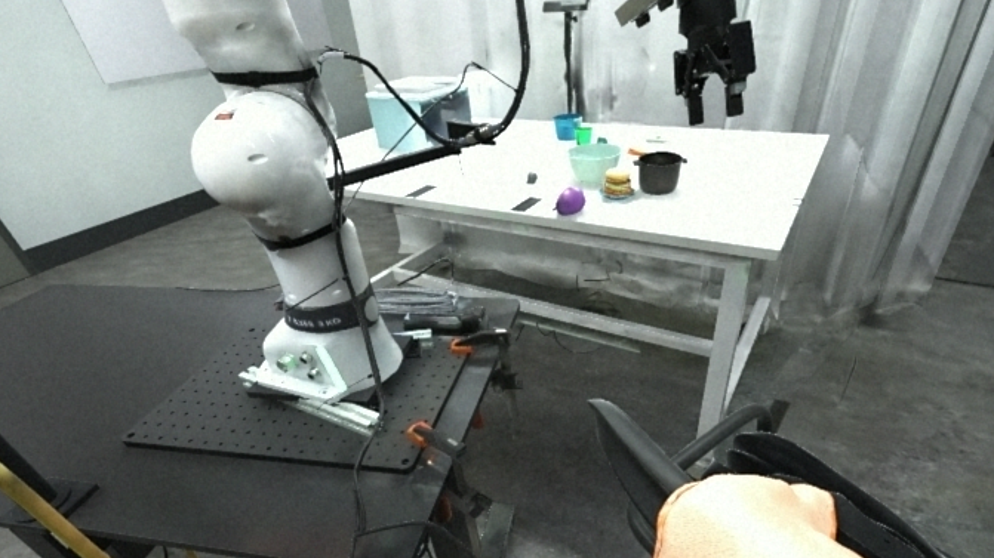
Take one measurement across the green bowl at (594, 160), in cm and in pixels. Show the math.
Physical span ~ 13.8 cm
Edge pixels: (569, 163), (619, 163)
Span in the image = 619 - 569 = 50 px
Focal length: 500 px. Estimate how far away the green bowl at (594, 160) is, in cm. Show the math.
Depth = focal length * physical span / span in the image = 500 * 13.8 / 50 = 138.0 cm
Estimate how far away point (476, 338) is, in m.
0.836
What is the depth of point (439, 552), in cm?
96.7
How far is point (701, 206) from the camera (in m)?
1.223
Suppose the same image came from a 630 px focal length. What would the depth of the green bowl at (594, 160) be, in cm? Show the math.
Depth = focal length * physical span / span in the image = 630 * 13.8 / 50 = 173.9 cm
